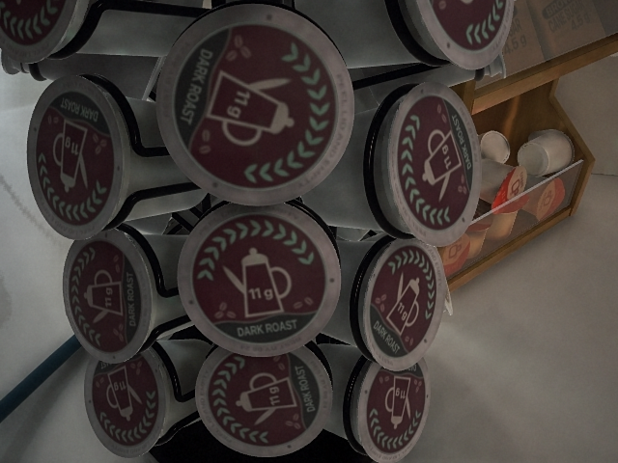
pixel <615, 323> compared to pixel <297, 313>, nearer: pixel <297, 313>
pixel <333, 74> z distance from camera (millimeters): 155
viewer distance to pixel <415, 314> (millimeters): 230
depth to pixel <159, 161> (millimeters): 194
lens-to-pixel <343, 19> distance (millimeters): 165
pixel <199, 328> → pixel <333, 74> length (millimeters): 90
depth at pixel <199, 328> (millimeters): 195
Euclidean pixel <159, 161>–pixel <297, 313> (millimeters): 64
